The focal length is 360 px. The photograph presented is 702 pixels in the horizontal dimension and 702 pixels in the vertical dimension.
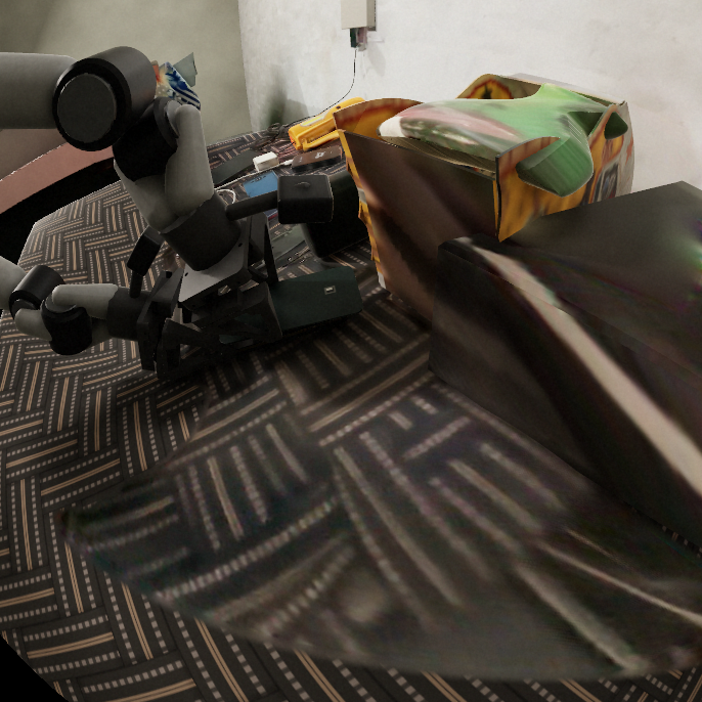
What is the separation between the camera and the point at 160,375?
1.127ft

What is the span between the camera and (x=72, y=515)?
0.768 feet

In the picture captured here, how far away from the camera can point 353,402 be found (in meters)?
0.295

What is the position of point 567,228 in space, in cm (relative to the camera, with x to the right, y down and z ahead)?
(14.3, -7.8, 20.0)

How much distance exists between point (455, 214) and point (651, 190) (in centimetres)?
24.2

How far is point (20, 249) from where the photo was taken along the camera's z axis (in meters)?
0.782

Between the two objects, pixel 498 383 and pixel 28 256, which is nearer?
pixel 498 383

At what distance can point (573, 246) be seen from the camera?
0.186 m

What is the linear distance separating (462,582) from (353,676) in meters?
0.085

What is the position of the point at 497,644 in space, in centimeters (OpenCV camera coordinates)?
(7.3, 17.2, 14.9)

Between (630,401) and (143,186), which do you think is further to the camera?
(143,186)

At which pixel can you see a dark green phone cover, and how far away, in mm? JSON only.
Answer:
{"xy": [297, 295], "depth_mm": 363}

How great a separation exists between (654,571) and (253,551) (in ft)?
0.907

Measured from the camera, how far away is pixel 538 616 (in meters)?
0.155

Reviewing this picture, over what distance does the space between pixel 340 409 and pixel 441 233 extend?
6.20 inches

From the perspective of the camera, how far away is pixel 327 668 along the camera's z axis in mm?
152

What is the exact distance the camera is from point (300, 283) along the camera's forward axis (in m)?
0.372

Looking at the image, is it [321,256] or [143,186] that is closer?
[143,186]

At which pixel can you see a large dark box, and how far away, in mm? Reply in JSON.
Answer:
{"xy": [657, 395], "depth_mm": 132}
